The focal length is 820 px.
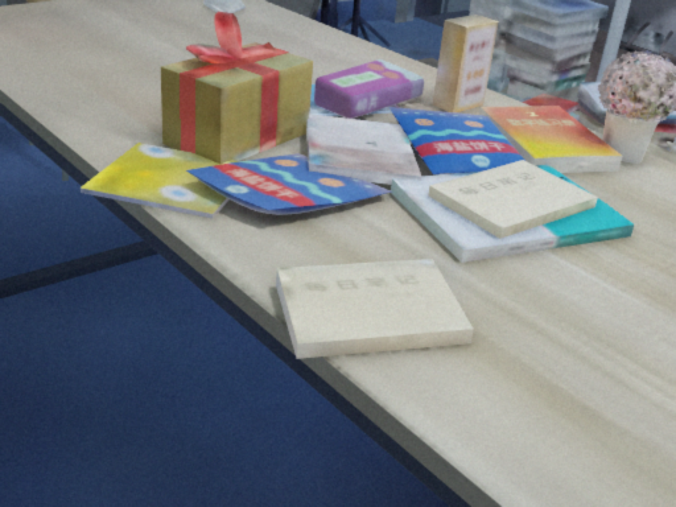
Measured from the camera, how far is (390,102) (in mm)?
1451

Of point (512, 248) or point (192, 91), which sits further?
point (192, 91)

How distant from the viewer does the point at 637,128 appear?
4.288 ft

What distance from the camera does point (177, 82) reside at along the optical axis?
1.18 meters

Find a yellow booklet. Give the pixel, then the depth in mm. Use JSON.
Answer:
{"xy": [152, 168], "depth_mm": 1158}

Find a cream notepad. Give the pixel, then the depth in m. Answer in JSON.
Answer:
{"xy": [398, 309], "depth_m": 0.876}

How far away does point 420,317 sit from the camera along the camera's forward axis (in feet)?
2.84

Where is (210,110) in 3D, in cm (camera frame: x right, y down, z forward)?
(-18.1, -20.4, 116.0)

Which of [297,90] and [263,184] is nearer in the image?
[263,184]

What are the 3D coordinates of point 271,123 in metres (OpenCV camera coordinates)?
(-0.102, -0.199, 1.250)

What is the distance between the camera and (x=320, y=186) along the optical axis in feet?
3.66

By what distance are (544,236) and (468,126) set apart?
0.35 m

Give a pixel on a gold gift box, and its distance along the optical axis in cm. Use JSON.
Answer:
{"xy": [236, 119], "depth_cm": 118.3}

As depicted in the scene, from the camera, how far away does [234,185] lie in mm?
1089

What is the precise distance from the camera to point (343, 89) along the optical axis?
138.0cm

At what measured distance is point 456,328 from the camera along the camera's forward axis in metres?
0.85

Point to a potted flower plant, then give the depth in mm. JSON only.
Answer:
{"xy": [631, 106], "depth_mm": 1281}

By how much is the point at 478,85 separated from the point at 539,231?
512 mm

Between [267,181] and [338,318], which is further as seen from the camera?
[267,181]

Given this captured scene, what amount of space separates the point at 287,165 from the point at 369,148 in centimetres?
14.4

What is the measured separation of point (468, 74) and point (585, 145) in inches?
10.34

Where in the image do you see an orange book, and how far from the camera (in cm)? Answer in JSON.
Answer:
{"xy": [553, 132], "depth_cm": 136.1}
